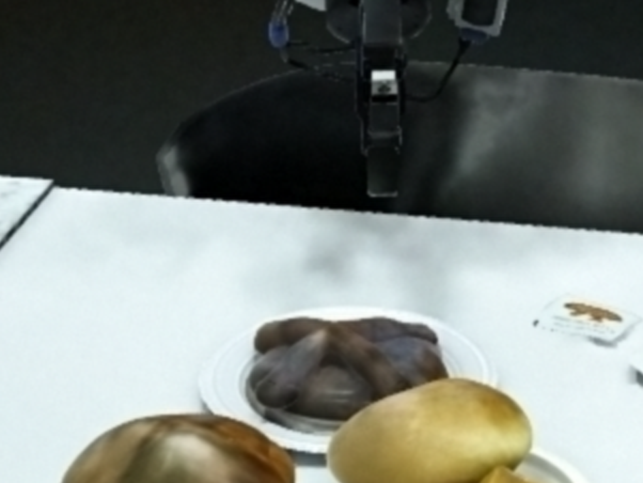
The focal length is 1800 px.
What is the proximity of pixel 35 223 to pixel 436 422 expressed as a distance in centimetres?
51.9

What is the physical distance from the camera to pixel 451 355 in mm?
1178

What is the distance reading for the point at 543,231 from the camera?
136.7 cm

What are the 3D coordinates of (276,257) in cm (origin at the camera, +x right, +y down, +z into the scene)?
(-3.3, 1.2, 133.7)

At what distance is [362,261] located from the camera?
132.7cm

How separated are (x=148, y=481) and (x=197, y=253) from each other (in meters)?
0.466

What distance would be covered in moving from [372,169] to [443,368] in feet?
0.643

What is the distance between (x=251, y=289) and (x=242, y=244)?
0.076 metres

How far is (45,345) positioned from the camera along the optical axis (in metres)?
1.222

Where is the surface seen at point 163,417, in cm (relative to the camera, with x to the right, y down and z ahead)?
(-8.4, 9.3, 94.6)

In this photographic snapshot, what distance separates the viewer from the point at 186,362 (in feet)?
3.922

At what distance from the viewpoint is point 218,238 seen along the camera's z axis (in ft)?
4.496

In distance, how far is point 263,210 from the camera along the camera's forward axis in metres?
1.415

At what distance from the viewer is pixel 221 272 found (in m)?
1.317
